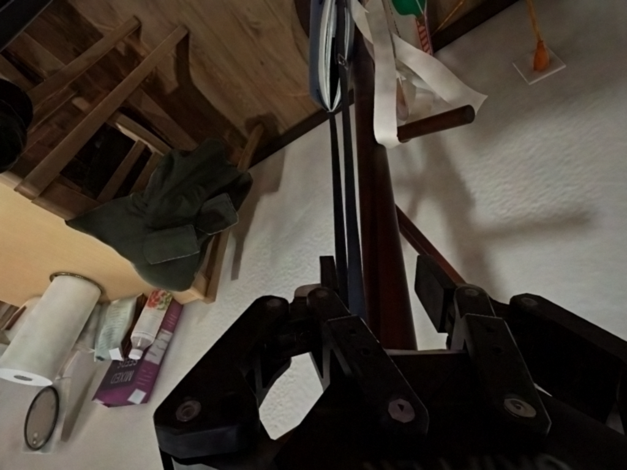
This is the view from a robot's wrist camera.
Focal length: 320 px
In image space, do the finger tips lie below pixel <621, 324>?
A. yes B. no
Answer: B. no
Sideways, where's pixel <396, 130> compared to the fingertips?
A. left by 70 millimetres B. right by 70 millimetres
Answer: B. right by 70 millimetres
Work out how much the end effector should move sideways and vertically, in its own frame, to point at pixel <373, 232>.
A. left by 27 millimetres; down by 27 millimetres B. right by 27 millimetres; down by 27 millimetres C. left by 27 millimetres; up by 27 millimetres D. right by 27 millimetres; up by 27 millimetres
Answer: B. right by 27 millimetres; down by 27 millimetres
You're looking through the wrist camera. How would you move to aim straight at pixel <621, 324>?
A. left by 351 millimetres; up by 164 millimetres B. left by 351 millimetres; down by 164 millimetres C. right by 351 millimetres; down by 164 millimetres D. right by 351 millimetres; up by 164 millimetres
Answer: C. right by 351 millimetres; down by 164 millimetres
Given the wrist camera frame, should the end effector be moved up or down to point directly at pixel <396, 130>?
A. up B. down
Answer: A. up
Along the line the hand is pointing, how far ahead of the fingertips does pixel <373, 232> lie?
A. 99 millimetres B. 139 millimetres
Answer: B. 139 millimetres
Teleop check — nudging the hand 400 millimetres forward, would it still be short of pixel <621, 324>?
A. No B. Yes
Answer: A. No
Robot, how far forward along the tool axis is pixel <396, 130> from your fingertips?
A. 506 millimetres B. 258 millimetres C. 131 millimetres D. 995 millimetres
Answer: B. 258 millimetres
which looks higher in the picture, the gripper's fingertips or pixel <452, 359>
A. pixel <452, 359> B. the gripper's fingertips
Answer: B. the gripper's fingertips
